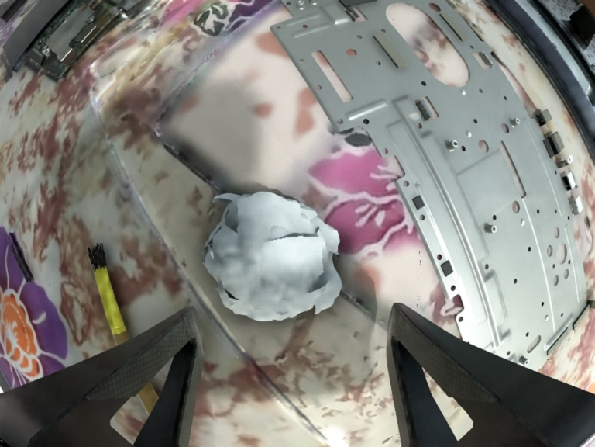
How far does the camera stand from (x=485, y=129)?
0.115 metres

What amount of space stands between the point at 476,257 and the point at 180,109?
0.160 metres

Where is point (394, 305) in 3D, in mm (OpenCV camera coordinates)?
(35, 29, 90)

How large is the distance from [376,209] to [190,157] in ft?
0.282

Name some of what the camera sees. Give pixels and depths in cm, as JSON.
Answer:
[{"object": "brush", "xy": [118, 334], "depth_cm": 10.1}, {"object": "motherboard", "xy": [49, 49], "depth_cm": 10.9}, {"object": "small black rod", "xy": [18, 254], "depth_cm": 10.5}, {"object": "white tissue wad", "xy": [270, 245], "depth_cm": 8.7}]

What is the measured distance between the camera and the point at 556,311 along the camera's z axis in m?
0.109

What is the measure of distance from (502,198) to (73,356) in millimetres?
257

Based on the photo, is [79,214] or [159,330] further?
[79,214]

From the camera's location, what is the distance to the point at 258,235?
87 millimetres

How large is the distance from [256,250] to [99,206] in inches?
3.66

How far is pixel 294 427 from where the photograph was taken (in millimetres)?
107

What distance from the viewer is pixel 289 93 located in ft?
0.381

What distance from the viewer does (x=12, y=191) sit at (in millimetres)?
112

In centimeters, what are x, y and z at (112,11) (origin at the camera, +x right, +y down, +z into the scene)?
(-13.0, -14.9, 11.5)

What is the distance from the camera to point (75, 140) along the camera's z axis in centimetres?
11.4

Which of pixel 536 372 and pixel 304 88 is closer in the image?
pixel 536 372

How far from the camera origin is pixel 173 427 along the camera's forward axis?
0.207 feet
